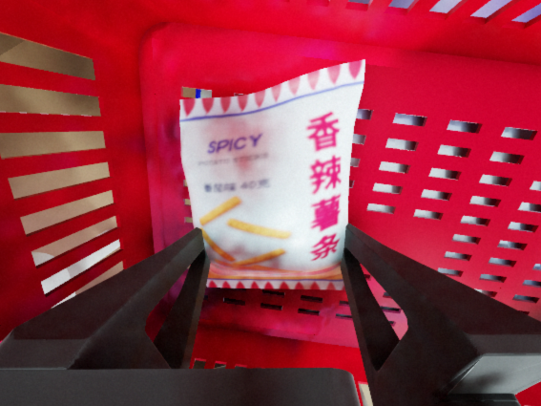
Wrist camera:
the white bag at (271, 161) depth from viewpoint:
3.6 in
distance camera to the spot at pixel (536, 70):
3.7 in
the spot at pixel (416, 225) z-depth:
4.8 in
